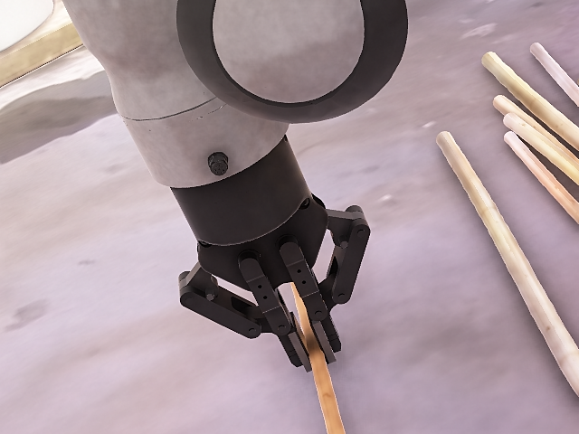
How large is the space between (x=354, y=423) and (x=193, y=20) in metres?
0.310

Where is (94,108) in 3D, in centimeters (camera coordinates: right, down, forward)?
(-24.6, -13.8, 131.6)

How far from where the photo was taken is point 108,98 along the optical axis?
133.0 centimetres

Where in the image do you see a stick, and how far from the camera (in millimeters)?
(519, 91), 921 millimeters

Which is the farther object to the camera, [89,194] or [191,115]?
[89,194]

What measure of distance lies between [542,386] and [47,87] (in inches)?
39.70

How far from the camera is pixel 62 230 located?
3.424 feet

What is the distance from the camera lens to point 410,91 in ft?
3.382

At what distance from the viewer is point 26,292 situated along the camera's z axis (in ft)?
3.141

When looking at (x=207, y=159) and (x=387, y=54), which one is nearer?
(x=387, y=54)

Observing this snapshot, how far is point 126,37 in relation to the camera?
0.527 meters

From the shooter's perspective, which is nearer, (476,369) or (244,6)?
(244,6)

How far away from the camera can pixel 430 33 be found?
1139mm

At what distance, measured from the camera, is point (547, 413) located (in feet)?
1.975

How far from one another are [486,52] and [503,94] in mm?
103

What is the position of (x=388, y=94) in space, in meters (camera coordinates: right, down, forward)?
(0.099, -0.123, 1.043)

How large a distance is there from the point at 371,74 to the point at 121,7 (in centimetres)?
14.3

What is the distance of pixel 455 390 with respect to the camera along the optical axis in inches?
25.43
